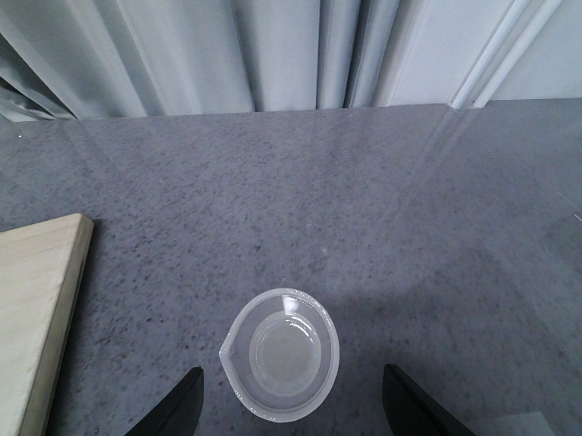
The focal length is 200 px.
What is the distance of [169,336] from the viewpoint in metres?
0.141

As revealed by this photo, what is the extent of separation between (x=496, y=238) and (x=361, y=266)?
0.453 feet

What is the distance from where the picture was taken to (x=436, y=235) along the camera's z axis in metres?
0.191

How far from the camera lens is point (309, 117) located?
12.99 inches

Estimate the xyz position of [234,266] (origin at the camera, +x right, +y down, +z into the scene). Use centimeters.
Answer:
(-4.9, 4.3, 17.3)

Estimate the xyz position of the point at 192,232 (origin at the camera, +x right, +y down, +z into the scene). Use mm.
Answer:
(-96, 14, 194)

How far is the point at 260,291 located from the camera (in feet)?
0.524

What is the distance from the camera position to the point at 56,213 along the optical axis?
0.682ft

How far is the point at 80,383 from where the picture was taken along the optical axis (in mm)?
126

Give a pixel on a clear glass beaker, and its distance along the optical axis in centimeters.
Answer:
(276, 346), 11.9 centimeters

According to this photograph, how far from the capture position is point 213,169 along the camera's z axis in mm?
250

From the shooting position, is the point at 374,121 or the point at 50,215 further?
the point at 374,121

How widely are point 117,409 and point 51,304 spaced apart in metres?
0.085

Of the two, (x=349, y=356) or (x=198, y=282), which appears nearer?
(x=349, y=356)

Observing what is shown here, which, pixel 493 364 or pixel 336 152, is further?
pixel 336 152

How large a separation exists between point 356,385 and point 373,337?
0.031 meters

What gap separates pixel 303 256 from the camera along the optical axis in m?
0.178

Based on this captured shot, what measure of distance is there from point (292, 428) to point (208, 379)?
0.191 ft
